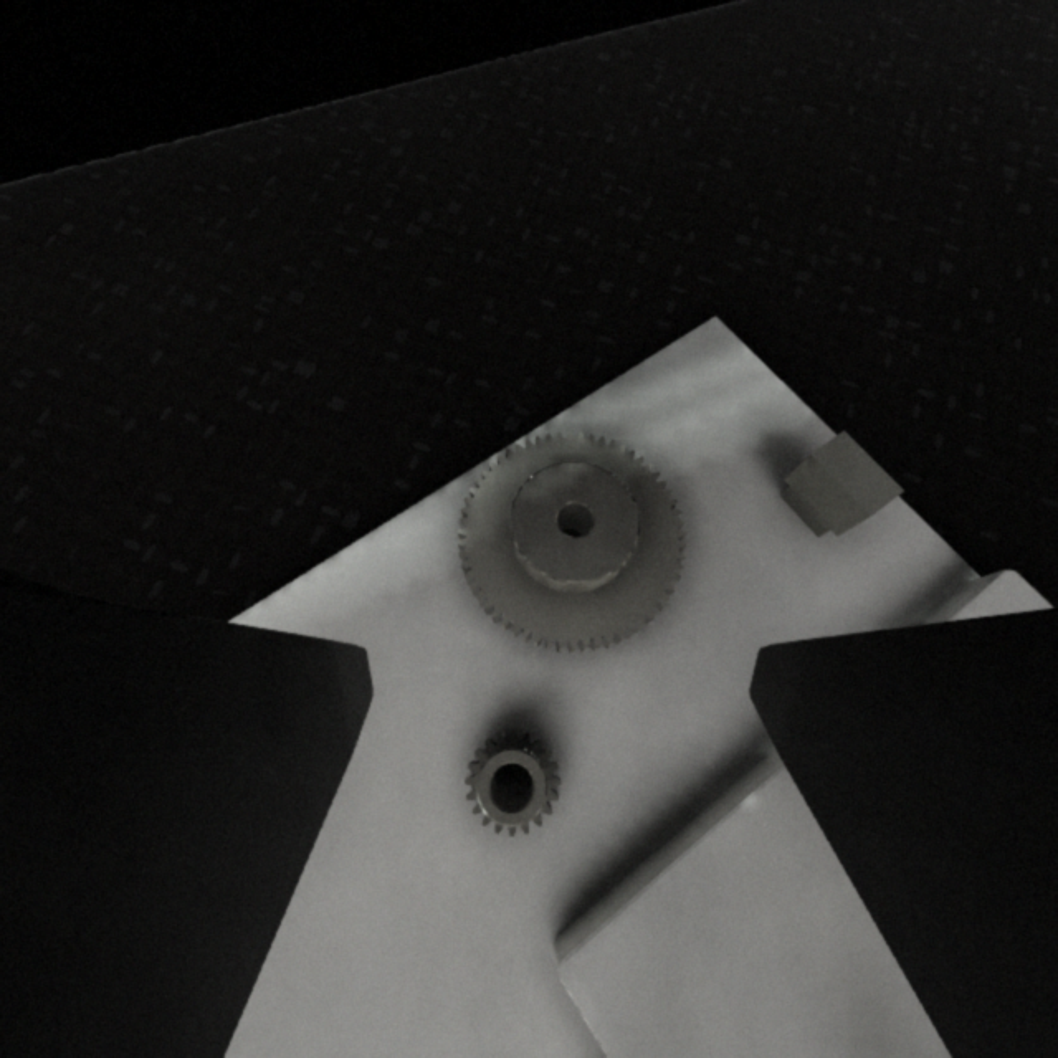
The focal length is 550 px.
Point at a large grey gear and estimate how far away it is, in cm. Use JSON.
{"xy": [619, 599], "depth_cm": 14.4}
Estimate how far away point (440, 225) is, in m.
0.206
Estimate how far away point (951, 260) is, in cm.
20.5
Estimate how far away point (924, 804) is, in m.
0.061
